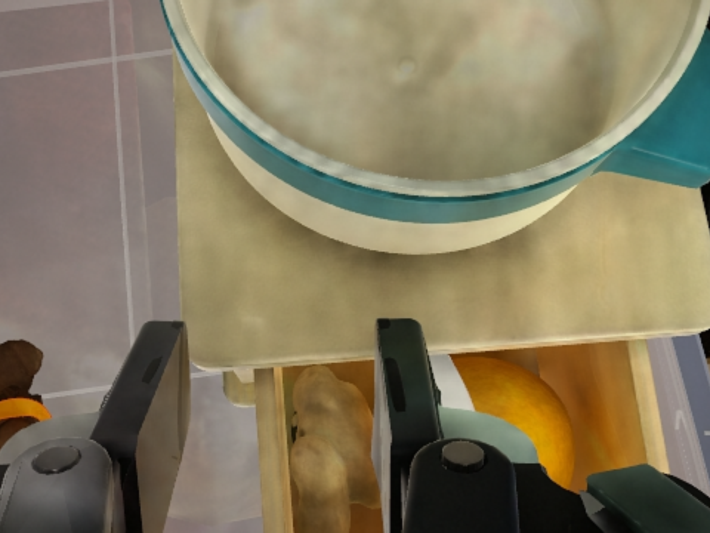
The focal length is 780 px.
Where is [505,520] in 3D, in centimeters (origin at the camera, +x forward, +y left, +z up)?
(8.0, -1.5, -2.6)

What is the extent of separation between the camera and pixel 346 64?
22.7 cm

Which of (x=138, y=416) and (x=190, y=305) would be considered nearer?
(x=138, y=416)

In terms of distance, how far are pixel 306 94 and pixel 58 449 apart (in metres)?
0.154

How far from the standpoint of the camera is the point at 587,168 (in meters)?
0.167

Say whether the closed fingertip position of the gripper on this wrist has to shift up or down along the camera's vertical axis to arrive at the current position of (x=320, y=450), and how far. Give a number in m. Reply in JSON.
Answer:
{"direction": "down", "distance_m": 0.039}

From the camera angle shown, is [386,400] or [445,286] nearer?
[386,400]

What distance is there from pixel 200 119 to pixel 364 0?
6.1 cm

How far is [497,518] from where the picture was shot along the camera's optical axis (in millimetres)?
80

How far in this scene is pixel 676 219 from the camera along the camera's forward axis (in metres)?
0.223

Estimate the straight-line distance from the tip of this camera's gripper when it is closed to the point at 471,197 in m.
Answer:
0.055

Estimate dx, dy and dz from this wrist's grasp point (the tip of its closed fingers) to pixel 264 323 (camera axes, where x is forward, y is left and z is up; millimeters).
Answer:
(73, 12, 2)

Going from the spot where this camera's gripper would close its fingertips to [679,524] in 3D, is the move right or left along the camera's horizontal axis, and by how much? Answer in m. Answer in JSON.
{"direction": "right", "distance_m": 0.046}

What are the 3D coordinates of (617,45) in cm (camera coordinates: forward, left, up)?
(22.1, -7.3, 6.2)

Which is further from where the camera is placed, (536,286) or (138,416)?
(536,286)

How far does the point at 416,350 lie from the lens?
0.119 meters

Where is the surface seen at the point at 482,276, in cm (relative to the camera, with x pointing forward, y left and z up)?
(21.5, -3.5, -0.3)

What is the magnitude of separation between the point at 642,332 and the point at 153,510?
0.151 m

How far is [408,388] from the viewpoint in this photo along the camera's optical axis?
0.109 metres

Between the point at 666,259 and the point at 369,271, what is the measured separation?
82mm

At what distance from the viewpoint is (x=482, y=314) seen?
212 millimetres

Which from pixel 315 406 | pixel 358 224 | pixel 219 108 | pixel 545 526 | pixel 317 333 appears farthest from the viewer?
pixel 315 406

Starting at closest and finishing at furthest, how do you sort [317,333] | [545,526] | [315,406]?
1. [545,526]
2. [317,333]
3. [315,406]

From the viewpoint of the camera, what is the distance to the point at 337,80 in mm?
226

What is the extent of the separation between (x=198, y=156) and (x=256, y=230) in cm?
2.8

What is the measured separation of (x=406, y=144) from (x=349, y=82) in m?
0.025

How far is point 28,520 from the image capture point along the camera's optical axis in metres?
0.079
